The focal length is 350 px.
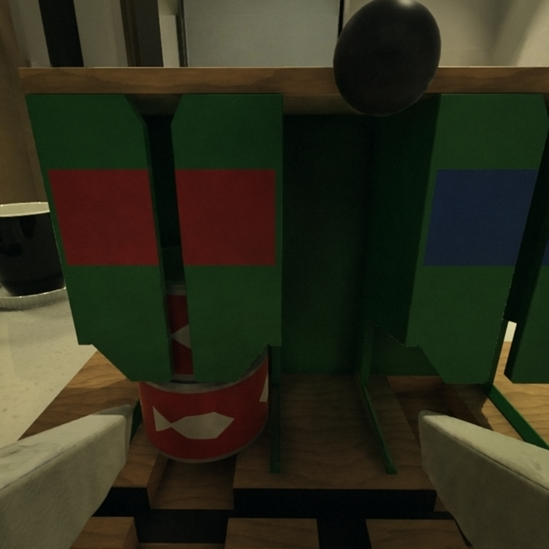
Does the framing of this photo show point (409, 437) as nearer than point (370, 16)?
No

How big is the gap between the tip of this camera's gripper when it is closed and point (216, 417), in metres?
0.038

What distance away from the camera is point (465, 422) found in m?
0.081

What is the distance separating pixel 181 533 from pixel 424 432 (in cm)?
9.3

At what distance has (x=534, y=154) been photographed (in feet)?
0.304

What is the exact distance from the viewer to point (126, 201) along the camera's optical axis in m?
0.098

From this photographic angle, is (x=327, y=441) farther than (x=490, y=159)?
Yes

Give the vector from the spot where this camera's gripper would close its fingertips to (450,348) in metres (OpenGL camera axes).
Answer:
(0.056, 0.019, -0.015)

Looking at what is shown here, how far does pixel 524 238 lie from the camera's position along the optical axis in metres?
0.146

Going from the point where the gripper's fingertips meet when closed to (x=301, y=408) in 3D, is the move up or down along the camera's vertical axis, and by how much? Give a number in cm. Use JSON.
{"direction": "down", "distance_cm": 2.0}

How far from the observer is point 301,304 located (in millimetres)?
175

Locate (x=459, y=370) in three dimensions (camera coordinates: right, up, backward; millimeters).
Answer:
(60, -31, -115)

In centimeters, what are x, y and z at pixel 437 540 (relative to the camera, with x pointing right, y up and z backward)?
(5.0, -8.2, -10.9)

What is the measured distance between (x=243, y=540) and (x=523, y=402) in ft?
0.464

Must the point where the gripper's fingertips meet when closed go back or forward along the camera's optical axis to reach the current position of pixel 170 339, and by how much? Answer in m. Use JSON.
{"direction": "forward", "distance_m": 0.018}

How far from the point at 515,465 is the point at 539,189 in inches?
4.83

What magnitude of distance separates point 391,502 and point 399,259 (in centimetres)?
8.8

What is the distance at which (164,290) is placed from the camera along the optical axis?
10.9cm

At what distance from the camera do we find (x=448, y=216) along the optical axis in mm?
98

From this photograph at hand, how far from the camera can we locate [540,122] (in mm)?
90

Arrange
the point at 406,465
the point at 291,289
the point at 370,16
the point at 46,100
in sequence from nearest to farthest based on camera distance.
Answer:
the point at 370,16 → the point at 46,100 → the point at 406,465 → the point at 291,289

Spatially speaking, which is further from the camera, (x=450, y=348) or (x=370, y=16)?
(x=450, y=348)

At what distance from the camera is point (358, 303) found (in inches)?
6.86

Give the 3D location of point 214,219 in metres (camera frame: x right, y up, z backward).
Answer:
(-0.017, 0.015, -0.099)

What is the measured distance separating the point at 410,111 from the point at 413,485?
4.98 inches

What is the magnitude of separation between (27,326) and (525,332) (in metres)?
0.396

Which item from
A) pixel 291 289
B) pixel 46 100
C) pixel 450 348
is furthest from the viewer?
pixel 291 289
